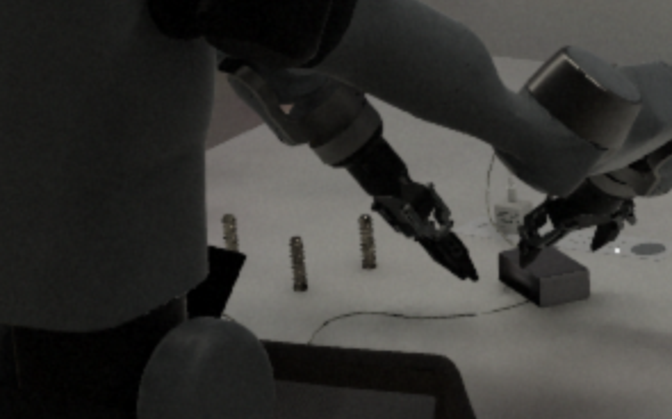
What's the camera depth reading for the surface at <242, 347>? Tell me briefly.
The camera is separated from the surface at <242, 347> by 10.1ft.
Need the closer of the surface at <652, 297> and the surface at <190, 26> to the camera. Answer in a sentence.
When the surface at <652, 297> and the surface at <190, 26> are compared by distance to the camera, the closer is the surface at <190, 26>.
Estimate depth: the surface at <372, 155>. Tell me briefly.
The surface at <372, 155> is at a depth of 11.9ft.
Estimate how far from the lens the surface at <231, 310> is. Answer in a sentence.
Looking through the camera, the surface at <231, 310> is about 12.5ft away.
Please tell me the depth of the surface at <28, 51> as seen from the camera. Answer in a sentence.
The distance between the lens and the surface at <28, 51> is 9.6ft.
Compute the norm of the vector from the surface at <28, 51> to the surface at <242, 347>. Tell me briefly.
Straight-line distance, the surface at <28, 51> to the surface at <242, 347>: 1.1ft.
